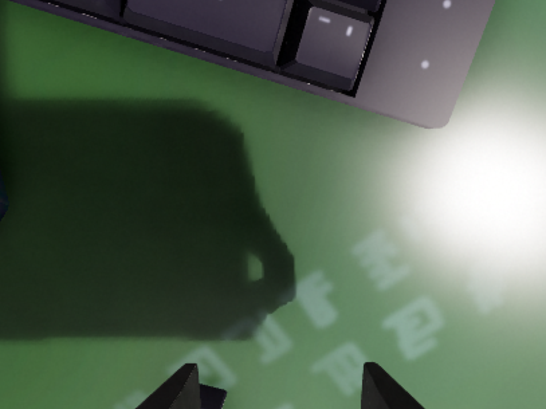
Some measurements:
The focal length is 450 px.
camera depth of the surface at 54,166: 13 cm
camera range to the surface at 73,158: 13 cm
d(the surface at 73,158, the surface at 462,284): 12 cm
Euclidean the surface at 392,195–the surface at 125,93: 8 cm
